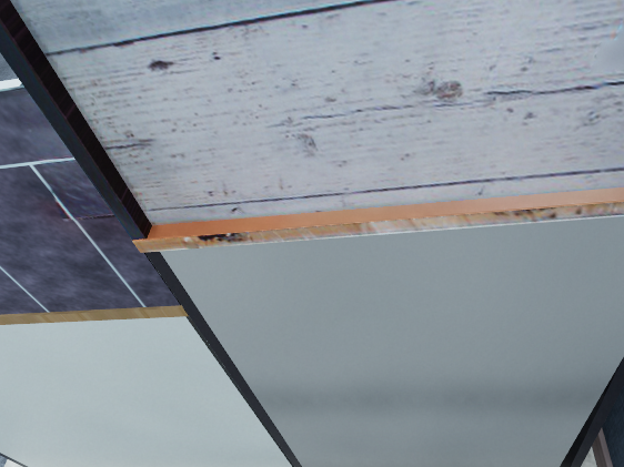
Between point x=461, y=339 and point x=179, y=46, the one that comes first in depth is point x=179, y=46.
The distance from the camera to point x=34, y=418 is 23.8 in.
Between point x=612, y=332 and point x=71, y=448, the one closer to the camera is point x=612, y=332.
